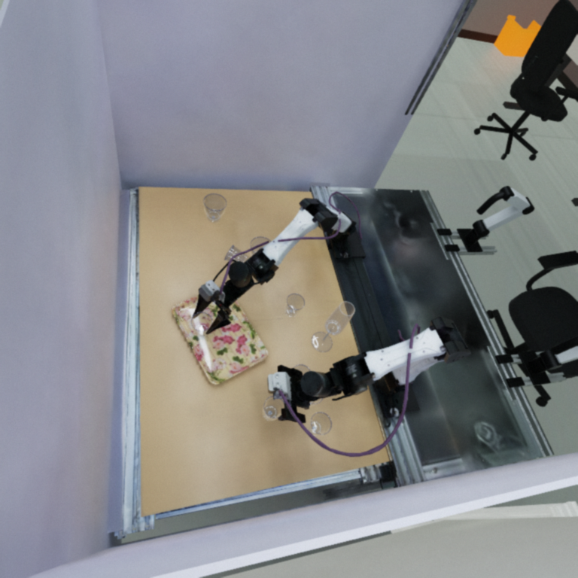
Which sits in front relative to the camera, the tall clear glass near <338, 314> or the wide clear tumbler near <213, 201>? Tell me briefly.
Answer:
That's the tall clear glass.
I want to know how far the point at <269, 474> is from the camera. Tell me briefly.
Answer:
Estimated at 42.3 inches.
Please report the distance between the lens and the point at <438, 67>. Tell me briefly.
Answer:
Roughly 52.9 inches from the viewpoint.
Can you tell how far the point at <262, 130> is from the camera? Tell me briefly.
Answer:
The camera is 56.4 inches from the point at <262, 130>.
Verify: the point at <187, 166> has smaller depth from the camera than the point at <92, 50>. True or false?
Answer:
false
